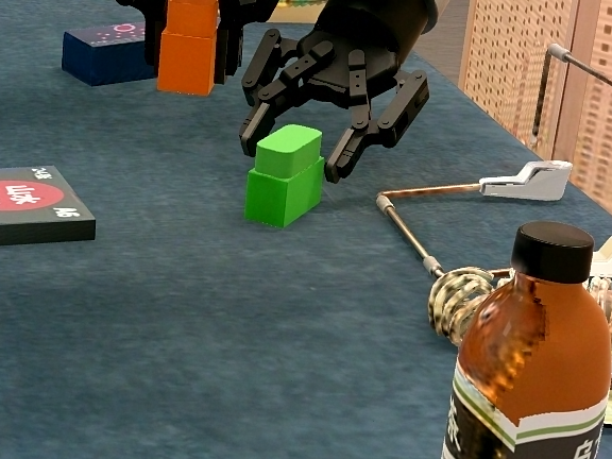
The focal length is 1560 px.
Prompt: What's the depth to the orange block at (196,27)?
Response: About 36.4 inches.

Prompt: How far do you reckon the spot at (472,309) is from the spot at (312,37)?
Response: About 13.1 inches.

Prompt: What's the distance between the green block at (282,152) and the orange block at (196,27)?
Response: About 7.0 inches.

